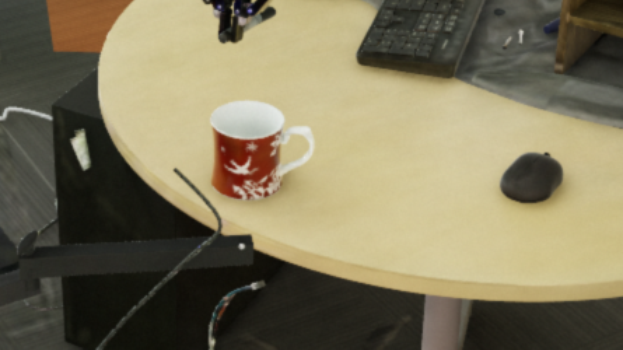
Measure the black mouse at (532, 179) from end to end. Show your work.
True size ≈ 6.5 cm
Edge pixels: (514, 161), (550, 197)
Size in pixels = √((550 - 514)² + (197 - 161)²) = 51 px
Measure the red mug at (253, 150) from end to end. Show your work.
True size ≈ 12.5 cm
Edge pixels: (212, 150), (313, 150)
Size in pixels = 313 - 212 = 101 px
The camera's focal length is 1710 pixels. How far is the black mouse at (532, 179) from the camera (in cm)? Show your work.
Distance from the camera = focal length · true size / size in pixels = 1710 · 6.5 / 51 = 217.9 cm
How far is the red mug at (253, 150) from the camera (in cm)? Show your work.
Distance from the camera = focal length · true size / size in pixels = 1710 · 12.5 / 101 = 211.6 cm
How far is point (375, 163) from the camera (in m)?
2.20
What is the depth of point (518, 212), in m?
2.09
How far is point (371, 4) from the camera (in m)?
2.59
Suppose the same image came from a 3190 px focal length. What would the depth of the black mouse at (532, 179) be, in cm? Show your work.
Distance from the camera = focal length · true size / size in pixels = 3190 · 6.5 / 51 = 406.6 cm
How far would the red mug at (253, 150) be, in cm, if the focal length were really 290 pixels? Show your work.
Distance from the camera = focal length · true size / size in pixels = 290 · 12.5 / 101 = 35.9 cm
